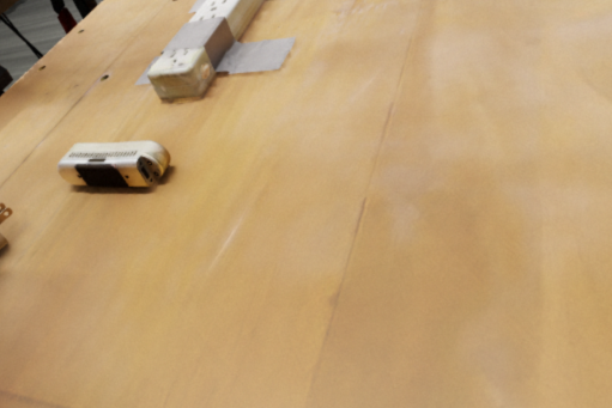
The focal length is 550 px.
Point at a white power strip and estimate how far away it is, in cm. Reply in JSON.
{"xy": [198, 71], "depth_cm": 43.0}
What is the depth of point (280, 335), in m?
0.24
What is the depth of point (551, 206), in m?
0.24
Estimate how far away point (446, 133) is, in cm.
29.9
